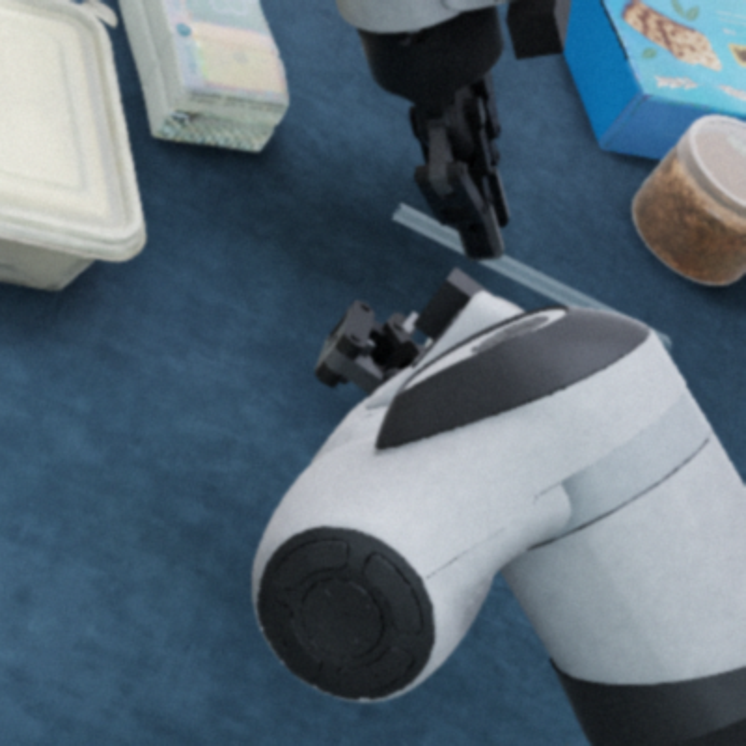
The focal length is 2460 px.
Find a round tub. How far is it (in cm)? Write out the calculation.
Position in the image: (718, 241)
Edge pixels: (648, 177), (732, 282)
Span in the image = √((732 - 648)² + (282 - 177)²) = 134 px
Physical span ≈ 8.2 cm
Depth = focal length · physical span / span in the image = 2460 · 8.2 / 134 = 150.5 cm
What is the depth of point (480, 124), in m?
1.342
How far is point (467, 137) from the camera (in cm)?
134.3
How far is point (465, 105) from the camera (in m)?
1.341
